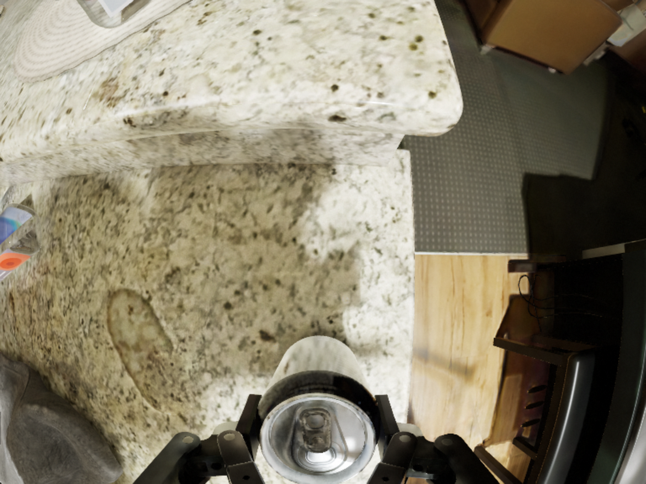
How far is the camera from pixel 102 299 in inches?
9.52

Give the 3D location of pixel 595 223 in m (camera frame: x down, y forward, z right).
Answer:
(-0.103, 1.159, 1.557)

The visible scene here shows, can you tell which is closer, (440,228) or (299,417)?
(299,417)

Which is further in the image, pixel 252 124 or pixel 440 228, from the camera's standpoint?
pixel 440 228

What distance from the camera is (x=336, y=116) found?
0.523ft

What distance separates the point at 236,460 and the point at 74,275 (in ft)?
0.958

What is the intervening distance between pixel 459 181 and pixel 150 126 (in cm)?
124.6

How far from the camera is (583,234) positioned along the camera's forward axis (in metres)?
1.148

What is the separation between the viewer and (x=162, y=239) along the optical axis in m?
0.252

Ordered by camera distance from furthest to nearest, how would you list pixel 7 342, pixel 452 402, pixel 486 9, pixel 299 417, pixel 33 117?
pixel 486 9 > pixel 452 402 > pixel 7 342 > pixel 33 117 > pixel 299 417

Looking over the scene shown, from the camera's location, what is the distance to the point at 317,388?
0.400 ft

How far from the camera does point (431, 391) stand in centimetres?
103.6

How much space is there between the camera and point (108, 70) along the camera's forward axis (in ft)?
0.501

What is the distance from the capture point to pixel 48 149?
0.161 m

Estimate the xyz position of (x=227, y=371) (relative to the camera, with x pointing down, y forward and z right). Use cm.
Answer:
(11.7, 23.6, -8.6)

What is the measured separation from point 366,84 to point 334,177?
118 millimetres

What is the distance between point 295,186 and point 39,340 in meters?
0.375

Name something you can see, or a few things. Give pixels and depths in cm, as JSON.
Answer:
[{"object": "stool", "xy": [595, 378], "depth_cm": 56.1}, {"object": "drink can", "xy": [320, 396], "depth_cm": 11.5}]
